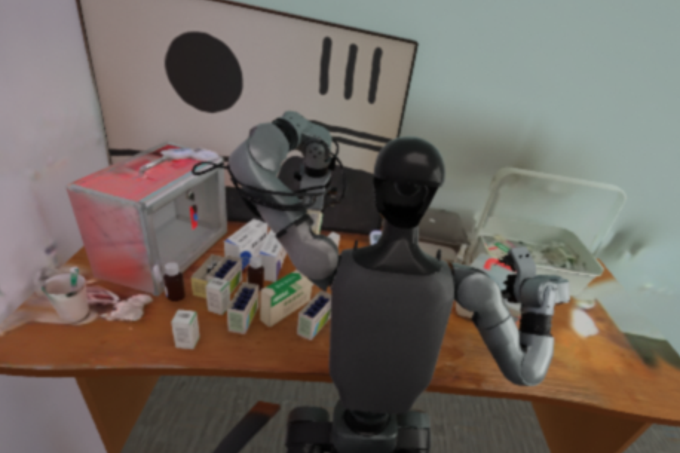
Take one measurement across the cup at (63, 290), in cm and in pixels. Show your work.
True span: about 10.4 cm
Edges: (62, 273), (67, 320)
Apparent span = sqrt((67 - 62)^2 + (320 - 273)^2) = 47 px
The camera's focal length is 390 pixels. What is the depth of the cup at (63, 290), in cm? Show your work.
Depth = focal length * true span / apparent span = 390 * 10.4 / 47 = 86.3 cm
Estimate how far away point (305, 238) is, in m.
0.638
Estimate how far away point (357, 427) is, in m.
0.772
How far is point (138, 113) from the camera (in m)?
1.074
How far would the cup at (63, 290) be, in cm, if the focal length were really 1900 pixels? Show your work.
Depth = focal length * true span / apparent span = 1900 * 10.4 / 47 = 420.4 cm
